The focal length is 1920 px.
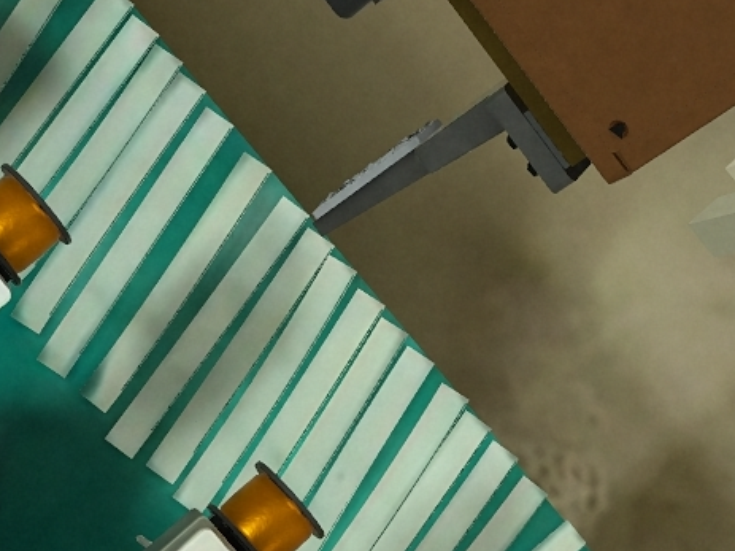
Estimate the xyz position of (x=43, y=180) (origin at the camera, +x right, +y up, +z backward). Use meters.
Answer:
(-0.128, 0.038, -0.760)

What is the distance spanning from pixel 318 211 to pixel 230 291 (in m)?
0.285

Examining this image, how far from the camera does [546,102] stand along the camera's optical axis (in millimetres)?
442

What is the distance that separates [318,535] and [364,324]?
0.254 m

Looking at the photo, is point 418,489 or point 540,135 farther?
point 418,489

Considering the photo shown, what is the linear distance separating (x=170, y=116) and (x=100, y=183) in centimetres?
3.9

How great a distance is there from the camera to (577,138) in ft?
1.435

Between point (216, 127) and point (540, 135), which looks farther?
point (216, 127)

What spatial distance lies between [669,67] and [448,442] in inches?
15.10

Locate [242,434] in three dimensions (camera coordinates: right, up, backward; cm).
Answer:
(-5.0, -6.4, -76.9)

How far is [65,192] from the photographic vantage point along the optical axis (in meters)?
0.761

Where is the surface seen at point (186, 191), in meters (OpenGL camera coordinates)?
(-0.073, 0.034, -0.771)

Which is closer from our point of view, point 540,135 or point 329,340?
point 540,135

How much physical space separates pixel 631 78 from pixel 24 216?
17.7 centimetres

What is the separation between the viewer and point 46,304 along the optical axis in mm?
756

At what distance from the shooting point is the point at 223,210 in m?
0.773

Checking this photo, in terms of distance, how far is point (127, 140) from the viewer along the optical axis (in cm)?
76.8

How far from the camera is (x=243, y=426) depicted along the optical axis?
2.524ft

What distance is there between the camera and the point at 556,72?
0.433m

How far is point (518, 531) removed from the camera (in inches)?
31.10
